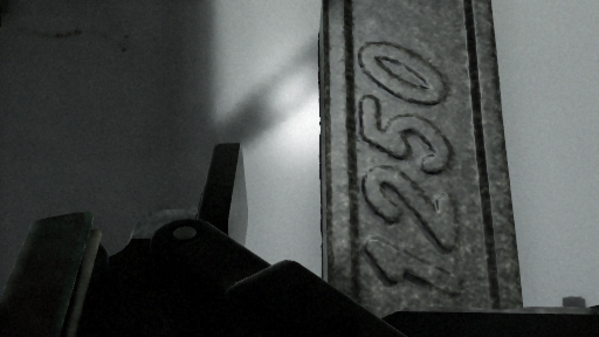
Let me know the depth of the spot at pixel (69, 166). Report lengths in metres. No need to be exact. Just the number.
0.22
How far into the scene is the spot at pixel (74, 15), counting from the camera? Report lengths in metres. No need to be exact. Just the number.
0.24
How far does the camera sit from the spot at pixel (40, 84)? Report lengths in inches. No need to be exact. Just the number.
9
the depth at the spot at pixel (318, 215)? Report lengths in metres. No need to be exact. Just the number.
0.21
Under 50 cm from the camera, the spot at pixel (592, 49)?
Yes.
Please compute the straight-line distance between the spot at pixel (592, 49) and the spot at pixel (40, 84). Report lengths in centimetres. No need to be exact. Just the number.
18
